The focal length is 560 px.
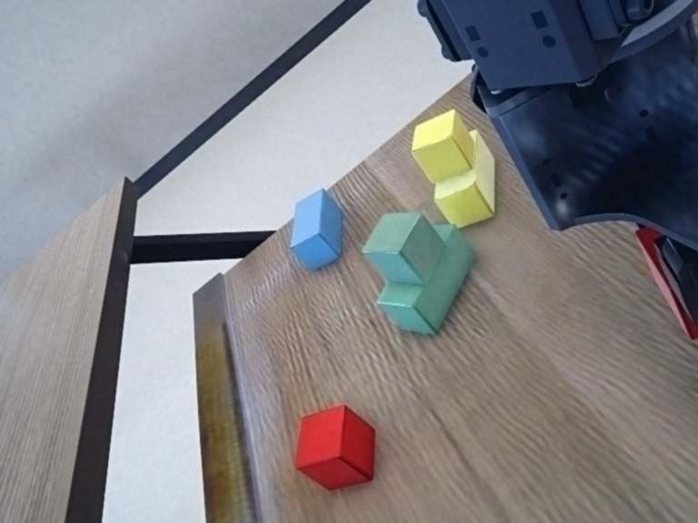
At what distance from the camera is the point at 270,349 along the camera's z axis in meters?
0.41

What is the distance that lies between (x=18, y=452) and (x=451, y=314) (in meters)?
0.23

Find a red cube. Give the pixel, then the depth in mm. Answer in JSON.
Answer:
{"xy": [349, 455], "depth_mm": 275}

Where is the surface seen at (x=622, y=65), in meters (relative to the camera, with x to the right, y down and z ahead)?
(0.061, -0.044, 0.126)

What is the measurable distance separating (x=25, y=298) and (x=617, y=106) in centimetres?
40.7

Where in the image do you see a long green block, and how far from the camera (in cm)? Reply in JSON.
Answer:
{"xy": [419, 312], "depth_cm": 31.2}

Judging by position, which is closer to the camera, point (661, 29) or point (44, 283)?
point (661, 29)

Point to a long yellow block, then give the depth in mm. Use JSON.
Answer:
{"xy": [462, 202], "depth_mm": 355}

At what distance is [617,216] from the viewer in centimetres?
14.7

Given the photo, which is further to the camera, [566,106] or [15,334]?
[15,334]

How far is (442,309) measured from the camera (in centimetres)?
32.5

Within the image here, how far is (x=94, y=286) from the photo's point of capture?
332 millimetres

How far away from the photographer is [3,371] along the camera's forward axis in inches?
12.99

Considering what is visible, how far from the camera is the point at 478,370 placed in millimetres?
291

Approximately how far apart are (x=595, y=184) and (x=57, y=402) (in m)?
0.24

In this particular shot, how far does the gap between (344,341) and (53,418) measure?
0.18 metres

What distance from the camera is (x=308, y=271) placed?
1.477ft

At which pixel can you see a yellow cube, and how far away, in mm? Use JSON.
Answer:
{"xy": [448, 136], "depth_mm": 340}

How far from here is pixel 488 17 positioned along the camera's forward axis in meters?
0.11

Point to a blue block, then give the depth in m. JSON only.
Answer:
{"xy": [316, 233], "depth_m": 0.420}

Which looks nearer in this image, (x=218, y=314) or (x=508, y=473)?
(x=508, y=473)

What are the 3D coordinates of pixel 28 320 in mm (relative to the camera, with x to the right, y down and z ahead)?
(-209, 38, 366)
